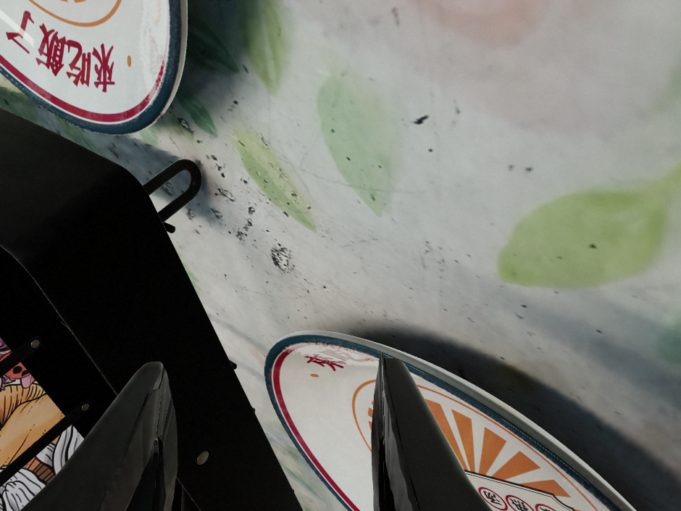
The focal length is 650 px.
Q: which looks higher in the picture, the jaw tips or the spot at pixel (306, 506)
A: the jaw tips
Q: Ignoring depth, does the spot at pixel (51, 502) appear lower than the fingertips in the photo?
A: yep
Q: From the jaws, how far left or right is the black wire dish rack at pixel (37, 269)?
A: left: 0.086 meters
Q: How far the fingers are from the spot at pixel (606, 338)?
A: approx. 0.095 meters
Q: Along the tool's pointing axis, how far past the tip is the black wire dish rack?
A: approx. 0.084 meters
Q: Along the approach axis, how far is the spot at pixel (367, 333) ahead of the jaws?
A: approx. 0.094 meters
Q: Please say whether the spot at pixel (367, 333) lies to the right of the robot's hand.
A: yep
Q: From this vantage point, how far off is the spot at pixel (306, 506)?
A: approx. 0.512 meters
